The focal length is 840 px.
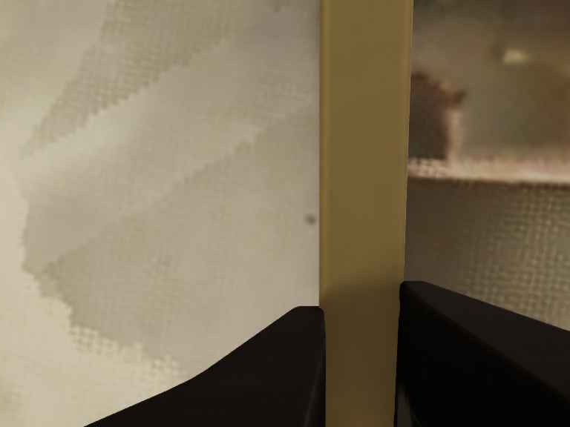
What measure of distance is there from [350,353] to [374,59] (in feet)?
0.09

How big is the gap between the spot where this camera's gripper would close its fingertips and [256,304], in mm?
83

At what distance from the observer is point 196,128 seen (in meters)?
0.17

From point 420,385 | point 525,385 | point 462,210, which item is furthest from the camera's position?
point 462,210

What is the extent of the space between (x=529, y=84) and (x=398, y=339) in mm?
102

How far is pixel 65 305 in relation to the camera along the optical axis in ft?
0.55

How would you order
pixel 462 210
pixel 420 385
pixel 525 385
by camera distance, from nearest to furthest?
pixel 525 385 → pixel 420 385 → pixel 462 210

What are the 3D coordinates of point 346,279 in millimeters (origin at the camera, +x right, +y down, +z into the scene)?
(6, 6, 76)

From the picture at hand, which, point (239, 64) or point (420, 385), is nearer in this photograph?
point (420, 385)

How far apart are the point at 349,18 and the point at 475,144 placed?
0.10 metres

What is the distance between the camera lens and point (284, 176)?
166 mm

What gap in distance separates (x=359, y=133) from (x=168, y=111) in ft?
0.34

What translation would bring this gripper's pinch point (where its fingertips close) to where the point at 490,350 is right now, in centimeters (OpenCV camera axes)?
(0.3, -0.7, -4.0)

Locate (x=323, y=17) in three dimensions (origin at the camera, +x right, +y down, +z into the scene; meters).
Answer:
(0.003, -0.016, 0.067)

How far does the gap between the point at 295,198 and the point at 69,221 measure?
0.04m

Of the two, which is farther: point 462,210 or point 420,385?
point 462,210

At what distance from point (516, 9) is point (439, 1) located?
0.01 m

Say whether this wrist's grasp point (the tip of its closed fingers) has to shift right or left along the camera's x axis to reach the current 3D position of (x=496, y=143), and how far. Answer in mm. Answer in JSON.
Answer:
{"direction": "right", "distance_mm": 35}

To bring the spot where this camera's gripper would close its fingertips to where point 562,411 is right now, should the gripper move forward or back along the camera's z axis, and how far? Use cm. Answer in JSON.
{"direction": "back", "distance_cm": 5.1}

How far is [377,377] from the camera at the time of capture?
0.08 meters

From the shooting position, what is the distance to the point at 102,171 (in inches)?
6.60

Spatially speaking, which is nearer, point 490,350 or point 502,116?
point 490,350

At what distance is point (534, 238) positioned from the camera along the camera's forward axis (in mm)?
163

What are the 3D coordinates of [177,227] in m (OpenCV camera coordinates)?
(-0.021, 0.003, 0.166)

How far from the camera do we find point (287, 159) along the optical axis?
16.6cm

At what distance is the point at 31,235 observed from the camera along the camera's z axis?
0.17 metres

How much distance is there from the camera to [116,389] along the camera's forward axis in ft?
0.54
